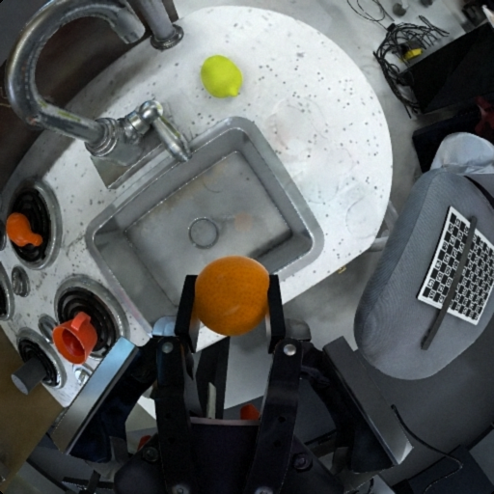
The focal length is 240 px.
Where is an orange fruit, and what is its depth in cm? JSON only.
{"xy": [234, 309], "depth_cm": 10.3}
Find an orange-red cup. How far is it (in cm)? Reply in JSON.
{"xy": [76, 326], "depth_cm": 22.4}
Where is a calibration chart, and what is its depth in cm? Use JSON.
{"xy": [444, 262], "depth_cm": 36.9}
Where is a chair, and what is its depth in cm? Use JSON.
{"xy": [382, 330], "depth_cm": 40.2}
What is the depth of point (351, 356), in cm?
8.0
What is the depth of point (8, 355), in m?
0.275
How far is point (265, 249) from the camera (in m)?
0.330
